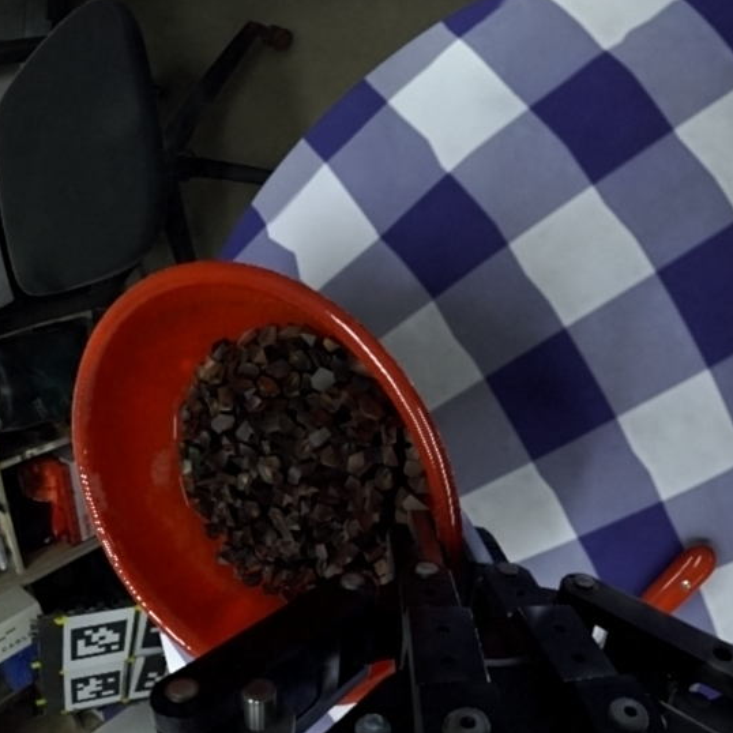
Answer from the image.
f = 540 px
What depth would a depth sensor at the camera report for the surface at x=698, y=660?
a) 0.181 m
b) 0.038 m
c) 0.083 m
d) 0.396 m
c
Does the red handled spoon at pixel x=683, y=585 appear closer to the camera than the surface at x=320, y=170 in this picture?
a) Yes
b) No
a
What is the true 3D distance from the red handled spoon at pixel x=683, y=585 to the surface at x=217, y=346?
a) 0.333 m
b) 0.216 m
b
closer to camera: the surface at x=350, y=8 or the surface at x=597, y=74?
a) the surface at x=597, y=74
b) the surface at x=350, y=8
a
